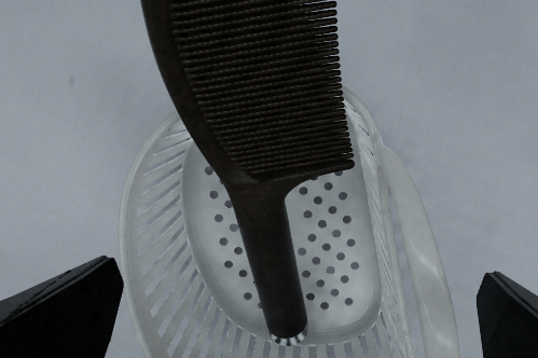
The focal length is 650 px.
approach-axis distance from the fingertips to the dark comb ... 6 cm.
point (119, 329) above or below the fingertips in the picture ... Below.
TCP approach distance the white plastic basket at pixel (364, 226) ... 11 cm.
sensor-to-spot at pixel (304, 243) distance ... 30 cm.
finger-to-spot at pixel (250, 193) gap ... 8 cm.
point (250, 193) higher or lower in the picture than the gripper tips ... Higher.
